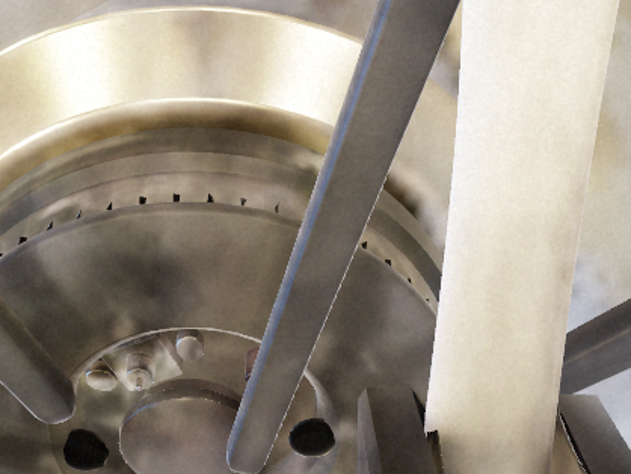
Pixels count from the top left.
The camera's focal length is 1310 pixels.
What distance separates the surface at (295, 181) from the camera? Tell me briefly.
From where the picture was taken, the surface at (295, 181) is about 25.6 cm away.
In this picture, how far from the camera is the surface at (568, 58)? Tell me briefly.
Looking through the camera, the surface at (568, 58) is about 12.8 cm away.
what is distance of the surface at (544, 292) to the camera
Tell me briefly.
The camera sees the surface at (544, 292) at a depth of 14.1 cm.
